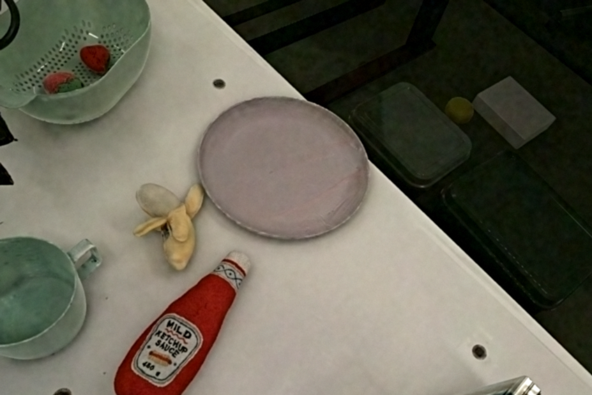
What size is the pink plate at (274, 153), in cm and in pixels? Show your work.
Physical size ≈ 27.3 cm
Edge pixels: (197, 167), (369, 167)
Size in pixels = 369 - 197 = 172 px
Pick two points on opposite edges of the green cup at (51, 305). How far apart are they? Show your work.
Physical size ≈ 12.8 cm
Edge pixels: (51, 242), (51, 353)
Size in pixels = 353 - 242 = 111 px
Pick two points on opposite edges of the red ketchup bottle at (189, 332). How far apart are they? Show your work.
Physical size ≈ 7.3 cm
Edge pixels: (162, 312), (210, 349)
Size in pixels = √((210 - 162)² + (349 - 312)²) = 61 px
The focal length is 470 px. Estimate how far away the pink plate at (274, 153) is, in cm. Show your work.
Depth = focal length · physical size / size in pixels = 470 · 27.3 / 172 = 74.6 cm
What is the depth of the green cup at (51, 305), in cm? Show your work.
Depth = focal length · physical size / size in pixels = 470 · 12.8 / 111 = 54.2 cm
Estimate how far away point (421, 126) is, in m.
1.443
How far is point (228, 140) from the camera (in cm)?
74.7
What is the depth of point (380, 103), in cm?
145.3
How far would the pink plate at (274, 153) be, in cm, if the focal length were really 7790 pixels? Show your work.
Depth = focal length · physical size / size in pixels = 7790 · 27.3 / 172 = 1236.4 cm
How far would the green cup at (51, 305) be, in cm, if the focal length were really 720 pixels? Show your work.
Depth = focal length · physical size / size in pixels = 720 · 12.8 / 111 = 83.0 cm
